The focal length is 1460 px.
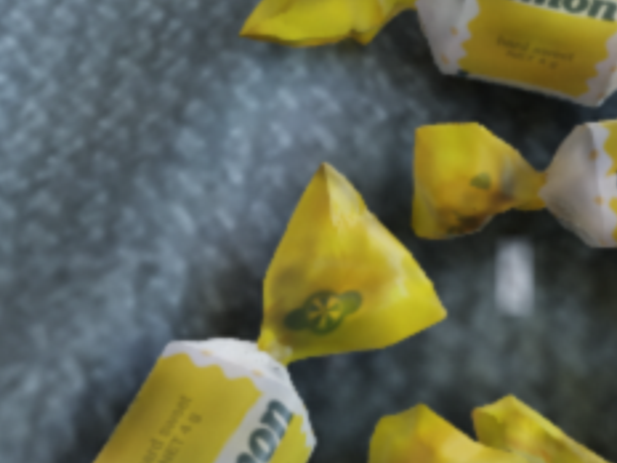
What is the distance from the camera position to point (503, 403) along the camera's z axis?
5.32 inches

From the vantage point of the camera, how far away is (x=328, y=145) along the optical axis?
156 mm

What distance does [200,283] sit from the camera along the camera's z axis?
0.14 metres

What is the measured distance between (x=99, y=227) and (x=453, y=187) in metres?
0.04

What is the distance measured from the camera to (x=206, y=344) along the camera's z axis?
13.1cm

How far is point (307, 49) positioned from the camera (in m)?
0.16

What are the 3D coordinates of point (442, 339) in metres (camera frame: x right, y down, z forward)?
(0.014, 0.011, 0.147)

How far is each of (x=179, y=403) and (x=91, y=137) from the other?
41 mm

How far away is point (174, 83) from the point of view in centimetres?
15.9

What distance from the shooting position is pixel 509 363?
0.15m

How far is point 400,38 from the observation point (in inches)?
6.44

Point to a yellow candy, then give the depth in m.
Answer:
[565,22], 0.150 m

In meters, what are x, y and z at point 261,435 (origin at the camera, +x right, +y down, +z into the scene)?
(-0.004, 0.017, 0.124)
